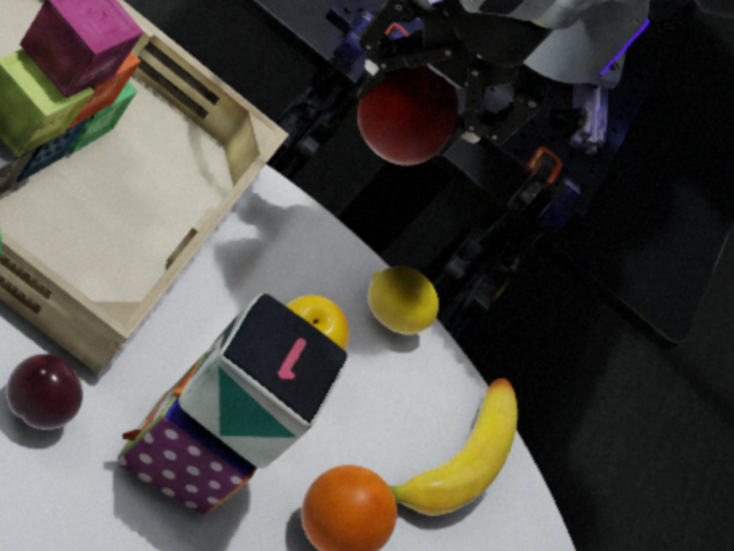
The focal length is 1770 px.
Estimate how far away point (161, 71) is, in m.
1.471
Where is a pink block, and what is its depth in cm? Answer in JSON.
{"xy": [74, 32], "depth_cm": 124.8}
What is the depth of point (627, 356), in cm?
279.6
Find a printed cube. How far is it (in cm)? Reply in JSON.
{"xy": [268, 379], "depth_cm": 118.4}
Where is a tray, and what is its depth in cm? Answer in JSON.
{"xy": [184, 160], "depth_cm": 146.4}
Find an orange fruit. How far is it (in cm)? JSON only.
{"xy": [335, 508], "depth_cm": 129.0}
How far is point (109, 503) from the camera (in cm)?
125.9
